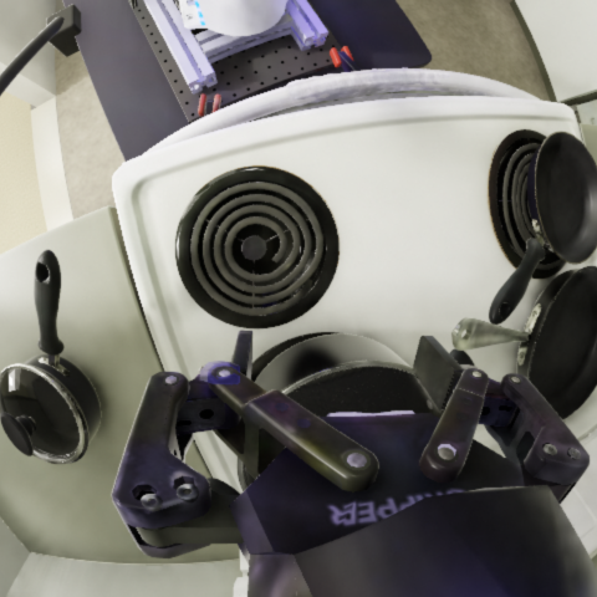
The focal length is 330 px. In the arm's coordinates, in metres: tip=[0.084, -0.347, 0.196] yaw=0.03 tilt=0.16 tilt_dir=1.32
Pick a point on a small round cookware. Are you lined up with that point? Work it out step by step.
Small round cookware: at (31, 416)
Going straight down, the gripper lands at: (290, 276)
Offset right in the picture ≈ -0.320 m
Offset up in the picture ≈ -0.162 m
Picture right, in the arm's axes = (cos(yaw), sin(yaw)) = (cos(0.03), sin(0.03)) = (1.000, 0.030)
Picture up, in the arm's axes = (-sin(yaw), cos(yaw)) = (-0.030, 1.000)
Move = offset right * picture right + offset up * picture up = -0.320 * (1.000, 0.030) + (-0.162) * (-0.030, 1.000) = (-0.315, -0.172) m
New position = tip + move = (0.084, -0.347) + (-0.315, -0.172) = (-0.231, -0.519) m
Distance to move = sqrt((-0.315)^2 + (-0.172)^2) = 0.359 m
Lined up (within 0.02 m)? 0.359 >= 0.02, so no
